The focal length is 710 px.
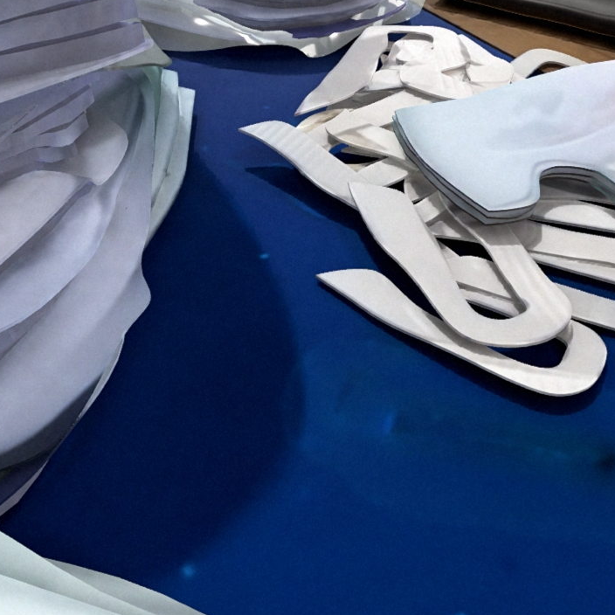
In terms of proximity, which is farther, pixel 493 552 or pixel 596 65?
pixel 596 65

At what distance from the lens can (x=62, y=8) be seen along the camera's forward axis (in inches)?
9.71

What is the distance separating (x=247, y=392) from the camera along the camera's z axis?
31.0cm

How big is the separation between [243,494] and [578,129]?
29.1 centimetres

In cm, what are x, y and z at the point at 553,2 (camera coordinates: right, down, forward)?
(19.0, -23.6, 54.5)

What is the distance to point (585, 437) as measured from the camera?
0.957 feet

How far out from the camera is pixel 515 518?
0.874ft

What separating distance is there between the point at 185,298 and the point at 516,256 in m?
0.167

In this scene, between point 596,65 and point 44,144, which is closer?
point 44,144

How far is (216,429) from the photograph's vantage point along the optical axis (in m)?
0.296

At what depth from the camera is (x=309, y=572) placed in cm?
25.2

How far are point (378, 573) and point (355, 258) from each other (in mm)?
170

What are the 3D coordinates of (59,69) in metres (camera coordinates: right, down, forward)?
(-0.090, -0.087, 0.258)

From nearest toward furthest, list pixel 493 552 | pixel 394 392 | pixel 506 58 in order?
1. pixel 493 552
2. pixel 394 392
3. pixel 506 58

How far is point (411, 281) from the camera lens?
14.12 inches

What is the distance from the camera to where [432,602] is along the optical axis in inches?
9.63

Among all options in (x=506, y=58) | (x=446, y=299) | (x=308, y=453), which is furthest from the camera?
(x=506, y=58)

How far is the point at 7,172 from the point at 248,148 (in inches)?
7.76

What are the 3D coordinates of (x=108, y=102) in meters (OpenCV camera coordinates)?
(-0.109, -0.113, 0.390)

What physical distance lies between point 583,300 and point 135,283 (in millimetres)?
211

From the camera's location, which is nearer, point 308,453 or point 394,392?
point 308,453

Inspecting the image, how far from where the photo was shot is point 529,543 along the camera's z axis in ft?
0.850
